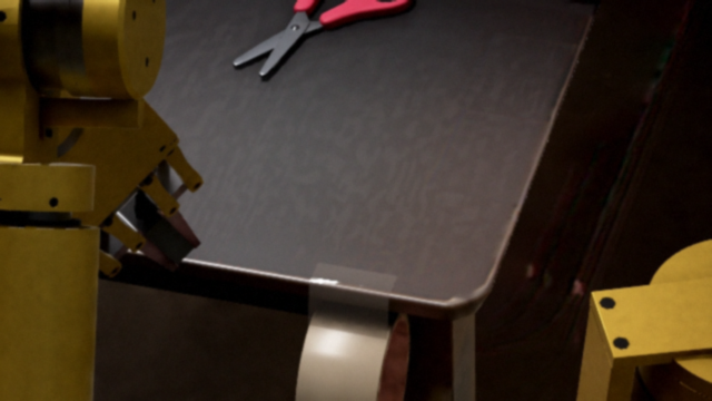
Question: Compute the depth of the pink handled scissors seen at (280, 48) in camera coordinates. Reply in plain English.
Answer: 1.70 m from the camera.

Question: Need the closer of the point at (0, 351) and the point at (356, 187) to the camera. Reply in plain English.
Answer: The point at (0, 351) is the nearer one.

Question: Could you tell me how far apart the point at (448, 85) and the pink handled scissors seen at (280, 48) really are? Reply in plain English.
Answer: Straight line: 0.11 m.

Question: What distance is the point at (708, 59) from the camera at? Reply in plain English.
Answer: About 2.94 m from the camera.

